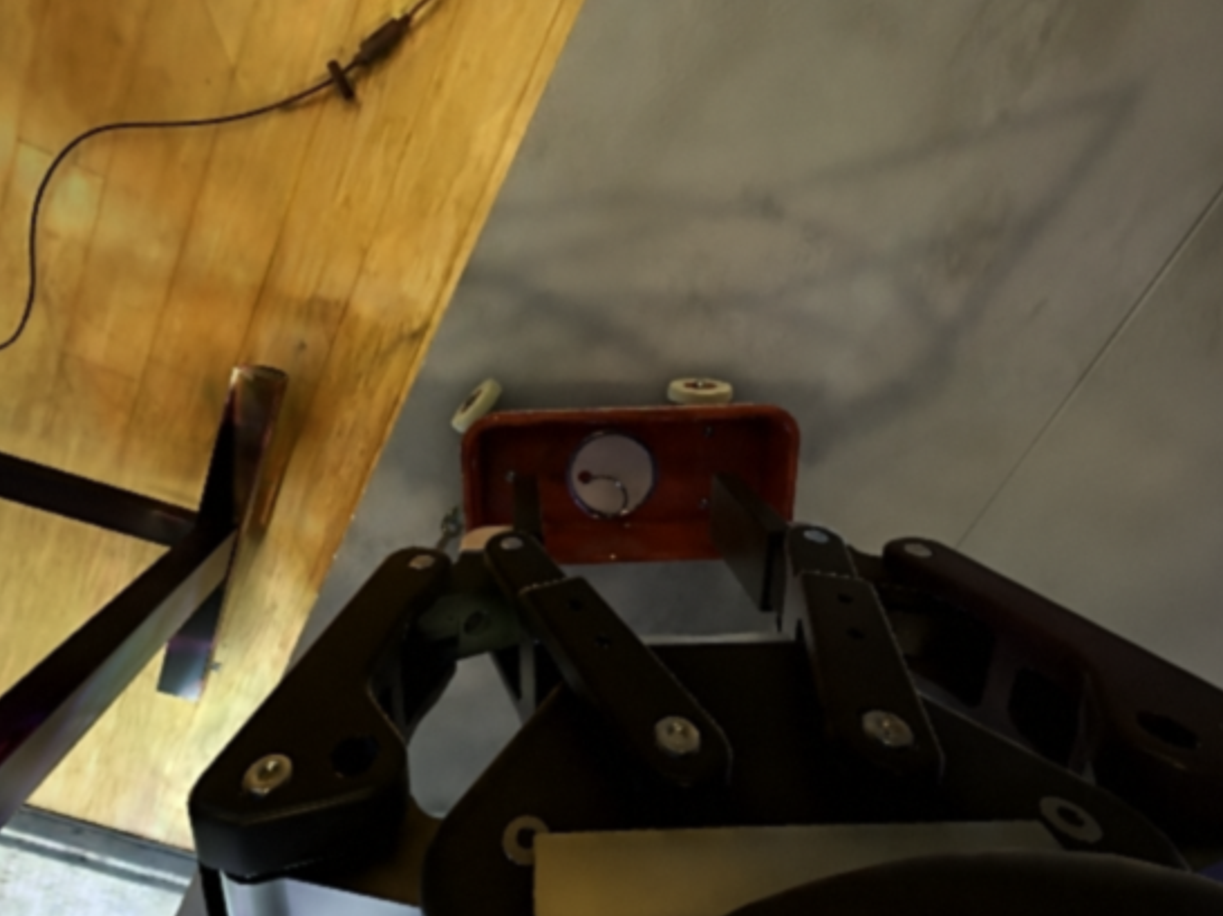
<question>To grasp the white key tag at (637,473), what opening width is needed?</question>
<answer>0.030 meters</answer>
